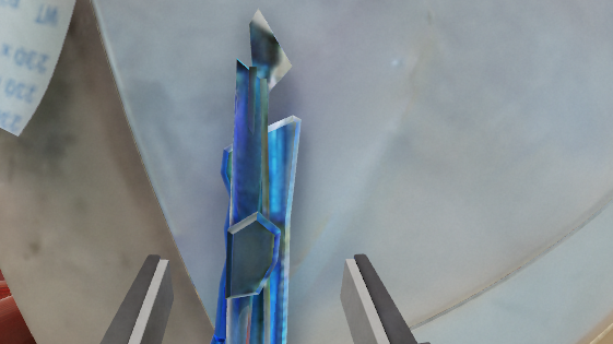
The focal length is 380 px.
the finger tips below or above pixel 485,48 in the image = below
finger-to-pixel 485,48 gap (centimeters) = 15
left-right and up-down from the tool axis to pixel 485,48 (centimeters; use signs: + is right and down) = 11, -8
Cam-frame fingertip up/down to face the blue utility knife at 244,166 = up
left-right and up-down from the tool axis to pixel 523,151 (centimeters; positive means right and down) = 14, -3
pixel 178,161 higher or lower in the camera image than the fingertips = higher
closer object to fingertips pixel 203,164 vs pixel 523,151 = pixel 203,164
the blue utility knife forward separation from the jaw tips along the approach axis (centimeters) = 3
